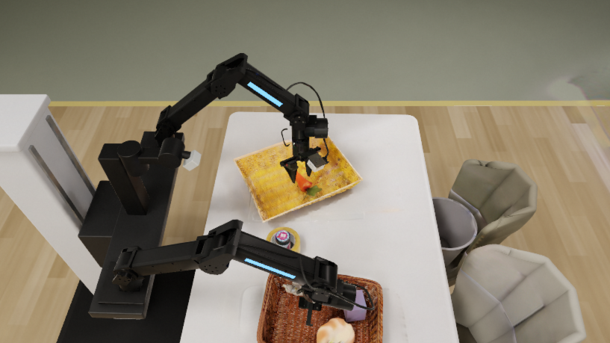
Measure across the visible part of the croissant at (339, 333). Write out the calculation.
Actual size ≈ 10.3 cm
Endpoints: (317, 332), (354, 335)
Size in the image = sqrt((354 - 317)^2 + (335 - 332)^2) = 37 px
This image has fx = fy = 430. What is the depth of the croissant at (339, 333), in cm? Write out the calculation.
Distance = focal length * actual size / size in the image = 430 * 10.3 / 37 = 119.7 cm
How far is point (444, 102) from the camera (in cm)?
300.4
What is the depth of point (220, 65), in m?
1.24
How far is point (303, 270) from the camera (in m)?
0.93
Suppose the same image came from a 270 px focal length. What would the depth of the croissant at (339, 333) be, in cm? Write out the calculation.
Distance = focal length * actual size / size in the image = 270 * 10.3 / 37 = 75.2 cm
